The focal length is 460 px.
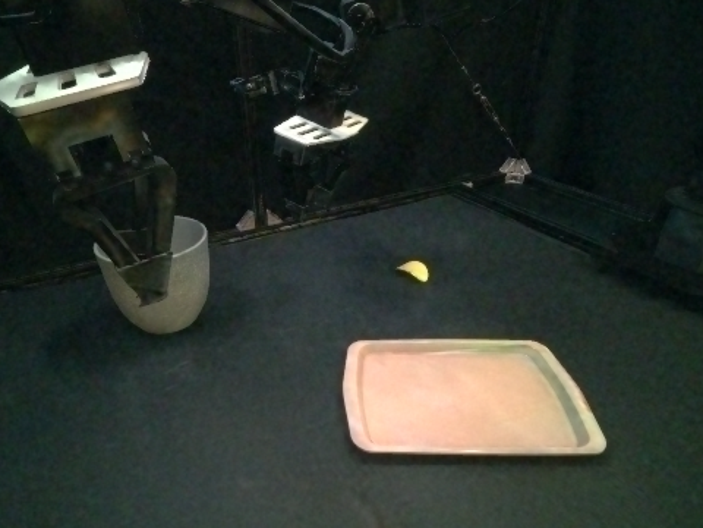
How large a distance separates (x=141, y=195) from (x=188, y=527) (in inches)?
9.79

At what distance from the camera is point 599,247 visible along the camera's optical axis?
0.677 metres

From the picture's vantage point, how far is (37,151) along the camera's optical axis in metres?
0.145

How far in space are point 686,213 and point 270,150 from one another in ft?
1.943

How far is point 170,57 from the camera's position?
24.68 inches

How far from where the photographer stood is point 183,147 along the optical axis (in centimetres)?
70.4

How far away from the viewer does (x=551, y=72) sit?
93.7 cm

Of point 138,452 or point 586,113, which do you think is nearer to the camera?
point 138,452

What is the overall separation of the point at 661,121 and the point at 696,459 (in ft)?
2.053

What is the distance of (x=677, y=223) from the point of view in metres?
0.608

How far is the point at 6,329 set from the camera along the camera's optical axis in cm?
53.3

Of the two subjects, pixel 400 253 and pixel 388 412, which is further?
pixel 400 253

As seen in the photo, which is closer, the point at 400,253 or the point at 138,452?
the point at 138,452

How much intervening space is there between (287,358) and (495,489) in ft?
0.781

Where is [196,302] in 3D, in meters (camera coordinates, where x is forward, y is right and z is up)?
(0.528, -0.183, -0.046)

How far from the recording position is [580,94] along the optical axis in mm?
896

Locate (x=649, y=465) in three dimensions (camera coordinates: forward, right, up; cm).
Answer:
(39.9, 24.6, -16.7)
